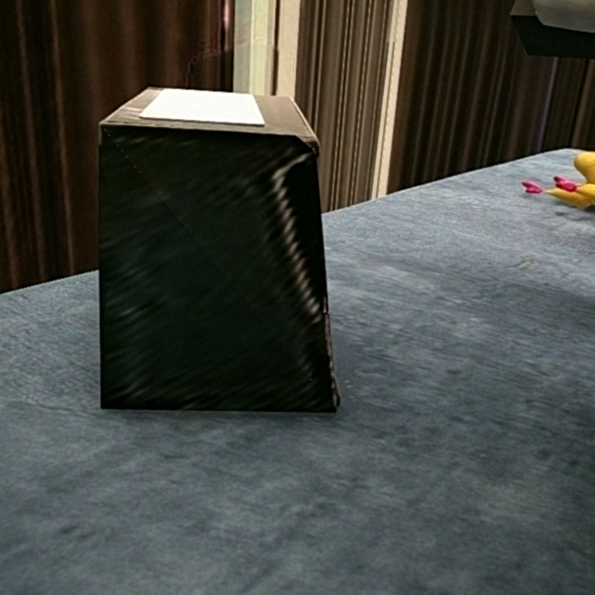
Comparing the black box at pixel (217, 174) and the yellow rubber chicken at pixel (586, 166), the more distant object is the yellow rubber chicken.
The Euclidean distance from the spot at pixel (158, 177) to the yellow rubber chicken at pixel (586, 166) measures 0.495 metres.
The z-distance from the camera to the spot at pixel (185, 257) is 0.215 metres.
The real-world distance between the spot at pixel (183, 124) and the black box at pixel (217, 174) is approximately 0.020 metres.
